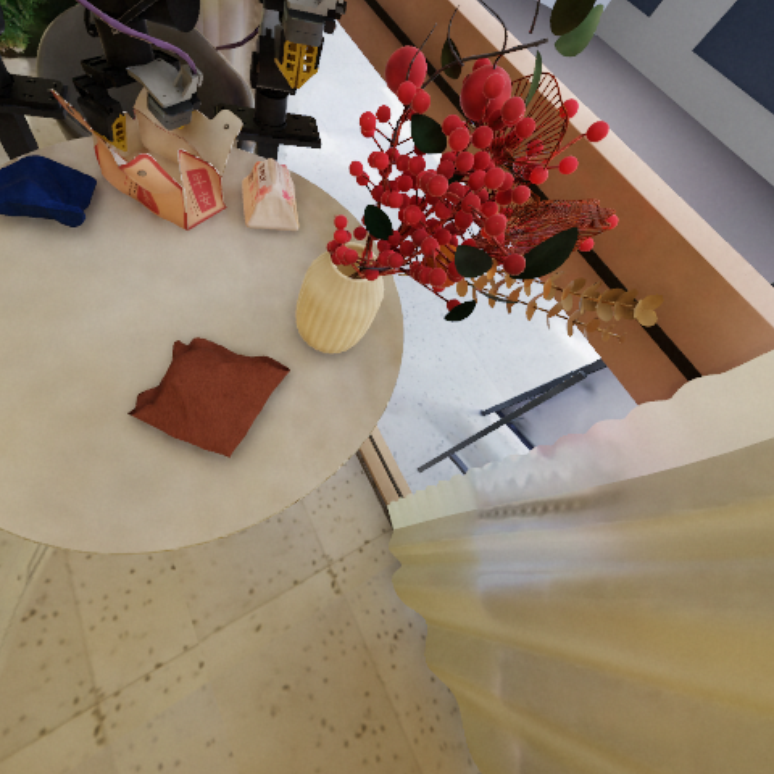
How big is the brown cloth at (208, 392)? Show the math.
Physical size ≈ 13.4 cm
Endpoints: (184, 440), (230, 350)
Size in the image = √((230 - 184)² + (440 - 350)²) = 101 px
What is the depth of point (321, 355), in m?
0.575
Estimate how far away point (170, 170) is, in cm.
67.0
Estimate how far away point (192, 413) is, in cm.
45.5
